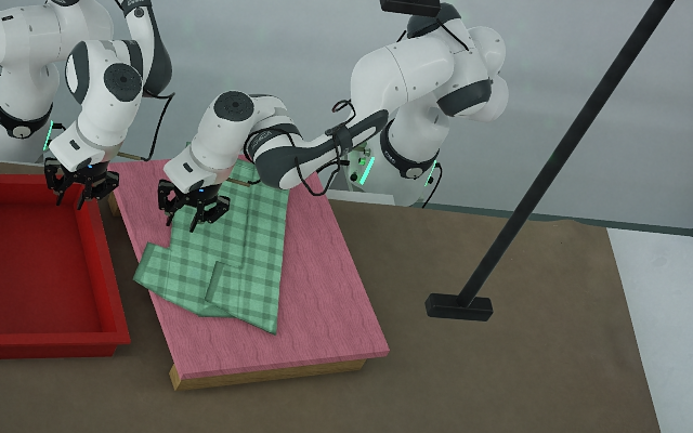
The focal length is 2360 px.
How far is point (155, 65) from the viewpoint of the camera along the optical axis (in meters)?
4.096

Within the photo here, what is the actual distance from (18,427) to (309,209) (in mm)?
767

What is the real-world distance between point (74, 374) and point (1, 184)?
39.6 cm

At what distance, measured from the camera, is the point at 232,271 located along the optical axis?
14.569ft

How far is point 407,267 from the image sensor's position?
186.67 inches

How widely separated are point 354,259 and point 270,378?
37.9cm

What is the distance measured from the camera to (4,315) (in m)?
4.319

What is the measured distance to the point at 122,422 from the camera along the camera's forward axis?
4.273 metres

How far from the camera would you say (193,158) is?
425.0 centimetres

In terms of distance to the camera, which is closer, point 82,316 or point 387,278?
point 82,316

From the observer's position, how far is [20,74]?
174.89 inches

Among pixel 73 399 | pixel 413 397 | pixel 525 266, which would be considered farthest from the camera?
pixel 525 266

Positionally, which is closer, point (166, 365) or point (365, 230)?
point (166, 365)

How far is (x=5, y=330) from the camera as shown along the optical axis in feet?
14.107

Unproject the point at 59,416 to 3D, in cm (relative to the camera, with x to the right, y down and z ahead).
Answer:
(-51.5, 35.8, 423.3)

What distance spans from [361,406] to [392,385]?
0.297 ft

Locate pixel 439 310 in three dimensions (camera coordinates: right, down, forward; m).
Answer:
(0.135, 0.137, 3.447)
